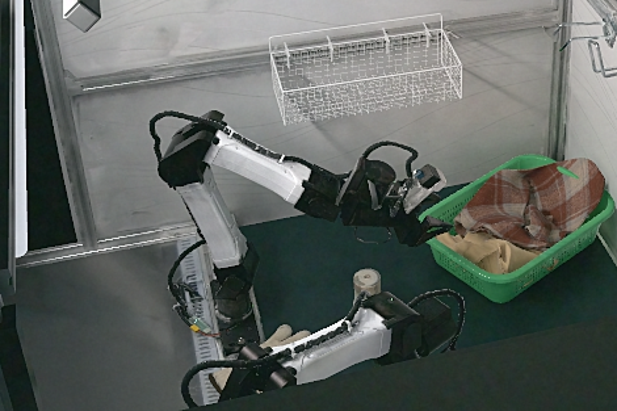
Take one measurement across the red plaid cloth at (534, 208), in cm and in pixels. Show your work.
True span ≈ 30.4 cm
Edge pixels: (454, 221), (601, 198)
Span in pixels = sqrt((601 - 454)^2 + (221 - 198)^2) = 149 px
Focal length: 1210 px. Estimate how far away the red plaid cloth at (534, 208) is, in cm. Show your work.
Distance from the camera = focal length * true span / span in pixels = 1210 * 30.4 / 149 = 246.9 cm
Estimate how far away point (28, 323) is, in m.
2.312
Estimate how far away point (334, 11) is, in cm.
240.7
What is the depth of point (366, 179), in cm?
208.5
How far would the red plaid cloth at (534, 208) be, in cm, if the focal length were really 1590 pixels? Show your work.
Distance from the camera = focal length * true span / span in pixels = 1590 * 30.4 / 149 = 324.4 cm
